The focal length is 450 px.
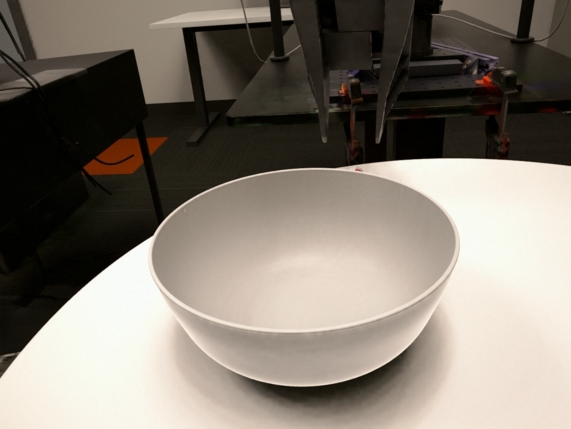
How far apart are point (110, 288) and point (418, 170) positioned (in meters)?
0.33

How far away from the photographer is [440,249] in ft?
0.86

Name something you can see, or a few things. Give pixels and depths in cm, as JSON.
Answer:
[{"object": "gray bowl", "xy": [330, 258], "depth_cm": 33.0}]

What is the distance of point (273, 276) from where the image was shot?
32.3 centimetres

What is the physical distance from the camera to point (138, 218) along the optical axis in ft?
6.63

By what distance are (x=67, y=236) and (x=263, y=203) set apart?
6.065ft

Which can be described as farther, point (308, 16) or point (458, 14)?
point (458, 14)

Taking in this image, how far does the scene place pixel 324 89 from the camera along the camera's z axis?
15.42 inches

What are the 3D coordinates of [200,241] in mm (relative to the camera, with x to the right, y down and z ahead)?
(-57, 19, 305)

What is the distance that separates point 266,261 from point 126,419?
139 millimetres

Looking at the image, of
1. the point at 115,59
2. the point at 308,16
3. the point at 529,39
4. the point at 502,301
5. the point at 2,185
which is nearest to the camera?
the point at 502,301

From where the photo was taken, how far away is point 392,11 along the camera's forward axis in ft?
1.11

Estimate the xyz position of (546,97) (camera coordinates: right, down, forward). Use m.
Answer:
(0.366, -0.164, 0.630)

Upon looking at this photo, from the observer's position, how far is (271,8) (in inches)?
39.42

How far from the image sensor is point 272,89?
2.680 ft

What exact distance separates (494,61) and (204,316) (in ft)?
2.28

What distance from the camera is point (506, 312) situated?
0.28m

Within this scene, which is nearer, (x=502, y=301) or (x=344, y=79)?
(x=502, y=301)
